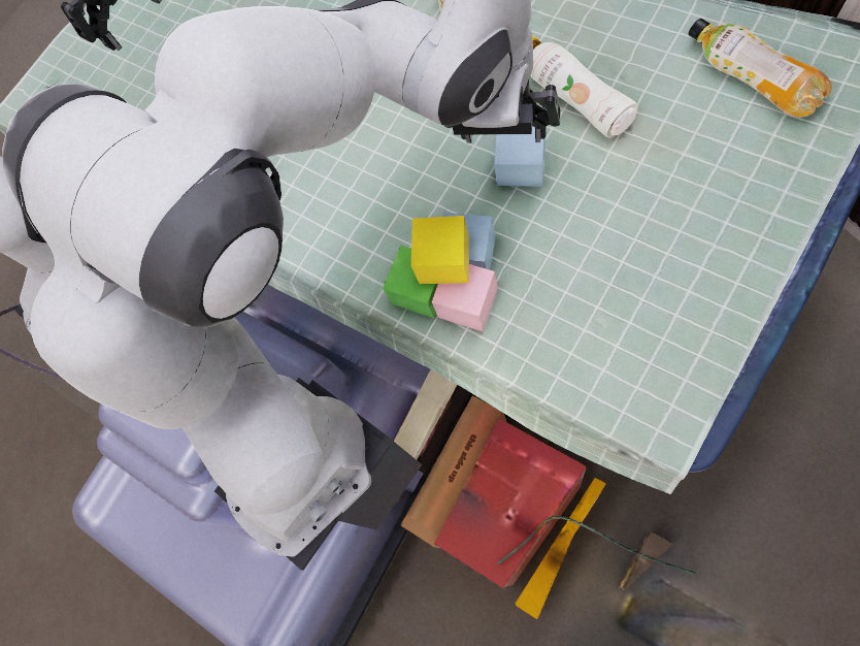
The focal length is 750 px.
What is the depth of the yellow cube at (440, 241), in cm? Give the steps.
True span ≈ 9.7 cm
Edges: (440, 216), (440, 283)
Apparent span = 283 - 216 = 67 px
Distance from the camera = focal length × true span / apparent span = 750 × 9.7 / 67 = 108.6 cm
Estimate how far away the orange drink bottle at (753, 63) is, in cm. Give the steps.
True span ≈ 19.6 cm
Edges: (700, 33), (822, 103)
Apparent span = √((822 - 700)² + (103 - 33)²) = 141 px
Distance from the camera = focal length × true span / apparent span = 750 × 19.6 / 141 = 104.3 cm
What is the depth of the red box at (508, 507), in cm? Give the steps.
True span ≈ 25.0 cm
Edges: (474, 570), (544, 443)
Apparent span = √((544 - 474)² + (570 - 443)²) = 145 px
Distance from the camera = focal length × true span / apparent span = 750 × 25.0 / 145 = 129.3 cm
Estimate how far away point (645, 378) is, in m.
1.007
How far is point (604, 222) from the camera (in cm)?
110.4
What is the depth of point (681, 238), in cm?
106.6
